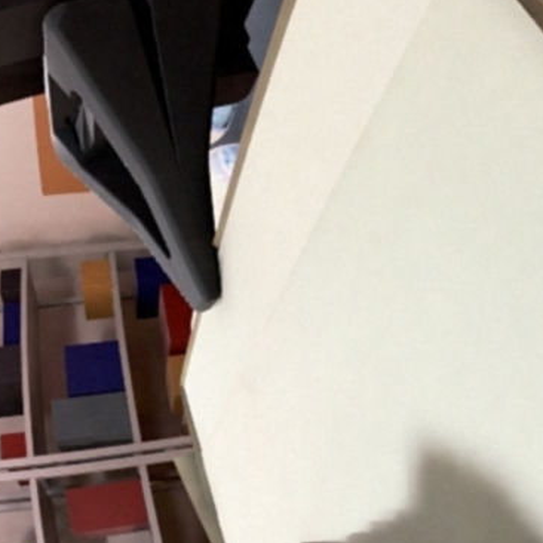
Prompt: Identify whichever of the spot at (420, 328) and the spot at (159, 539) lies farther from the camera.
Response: spot at (159, 539)

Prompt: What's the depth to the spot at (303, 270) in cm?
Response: 8.3

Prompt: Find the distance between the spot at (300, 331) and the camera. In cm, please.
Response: 8.7

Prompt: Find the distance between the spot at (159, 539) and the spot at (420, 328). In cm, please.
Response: 194.5

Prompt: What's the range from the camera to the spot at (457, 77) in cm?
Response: 4.5

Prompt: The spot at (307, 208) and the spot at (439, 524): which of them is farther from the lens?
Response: spot at (307, 208)

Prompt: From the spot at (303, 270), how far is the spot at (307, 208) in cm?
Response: 1.0

